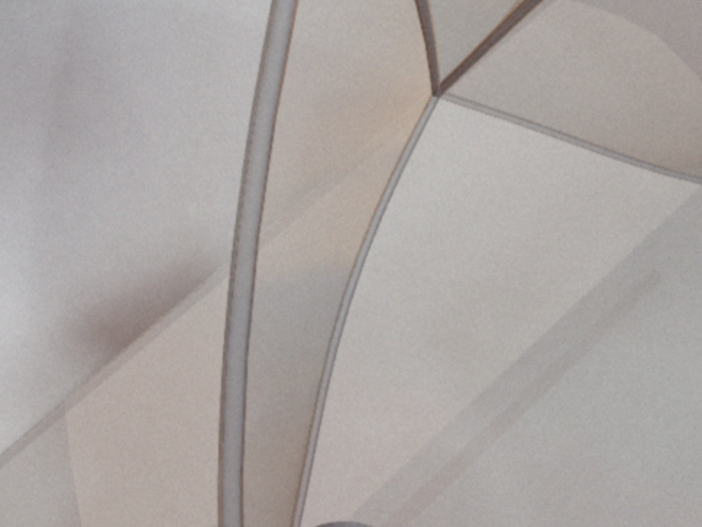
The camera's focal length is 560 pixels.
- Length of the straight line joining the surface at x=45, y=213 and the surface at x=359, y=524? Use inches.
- They're about 6.7 in apart.
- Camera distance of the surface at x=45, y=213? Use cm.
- The camera is 22.0 cm from the surface at x=45, y=213.
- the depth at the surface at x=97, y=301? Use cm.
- The depth is 22.9 cm.
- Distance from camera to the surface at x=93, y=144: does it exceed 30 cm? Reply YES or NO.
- NO
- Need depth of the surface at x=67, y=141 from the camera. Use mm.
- I'd estimate 219 mm.
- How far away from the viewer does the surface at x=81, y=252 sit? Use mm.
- Roughly 225 mm from the viewpoint.
